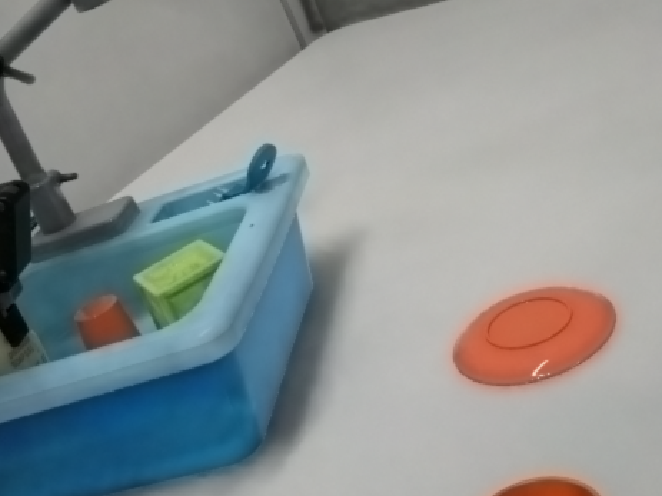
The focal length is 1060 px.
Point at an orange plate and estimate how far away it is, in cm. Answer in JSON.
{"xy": [495, 348], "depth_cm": 61.0}
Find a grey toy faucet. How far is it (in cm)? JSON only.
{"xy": [85, 233], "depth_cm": 78.4}
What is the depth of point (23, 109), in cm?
117.9
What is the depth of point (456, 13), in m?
1.422
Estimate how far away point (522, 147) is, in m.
0.896
